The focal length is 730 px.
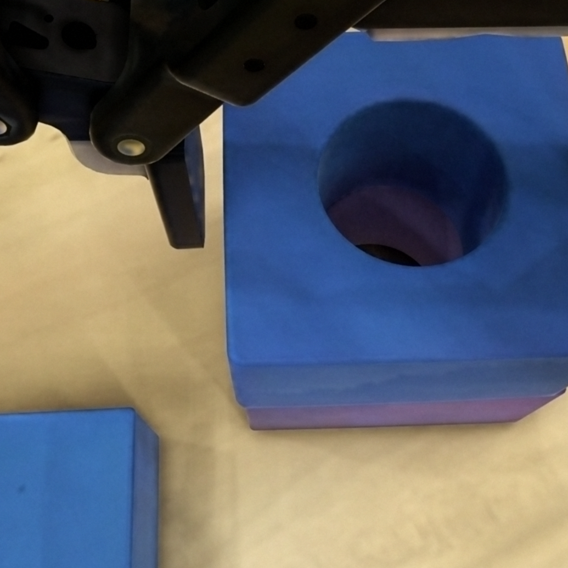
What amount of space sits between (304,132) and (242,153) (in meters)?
0.014

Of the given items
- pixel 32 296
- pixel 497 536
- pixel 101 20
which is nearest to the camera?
pixel 101 20

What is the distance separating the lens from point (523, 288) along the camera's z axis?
0.140 meters

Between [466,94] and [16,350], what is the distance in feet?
0.471

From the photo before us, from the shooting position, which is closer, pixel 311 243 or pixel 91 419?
pixel 311 243

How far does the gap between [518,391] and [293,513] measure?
7.2cm

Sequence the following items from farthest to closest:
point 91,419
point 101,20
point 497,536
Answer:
point 497,536 > point 91,419 > point 101,20

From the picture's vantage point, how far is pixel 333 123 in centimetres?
15.2

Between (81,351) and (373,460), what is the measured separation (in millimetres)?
90

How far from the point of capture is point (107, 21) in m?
0.108

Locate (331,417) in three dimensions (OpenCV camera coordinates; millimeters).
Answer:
(12, 35, 189)

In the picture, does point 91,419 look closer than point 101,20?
No

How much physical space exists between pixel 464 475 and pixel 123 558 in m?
0.096

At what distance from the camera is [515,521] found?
0.196 meters

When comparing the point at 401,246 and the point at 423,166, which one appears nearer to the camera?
the point at 423,166

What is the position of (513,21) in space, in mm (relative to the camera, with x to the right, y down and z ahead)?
(29, -33, 92)

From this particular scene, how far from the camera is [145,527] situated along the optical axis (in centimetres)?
17.5

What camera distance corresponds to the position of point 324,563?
0.630ft

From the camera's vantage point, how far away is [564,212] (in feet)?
0.479

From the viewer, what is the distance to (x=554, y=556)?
19.3cm

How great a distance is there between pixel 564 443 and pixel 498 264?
3.45 inches

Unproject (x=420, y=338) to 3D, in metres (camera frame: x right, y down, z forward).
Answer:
(0.025, 0.010, 0.135)

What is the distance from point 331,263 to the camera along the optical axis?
0.462ft
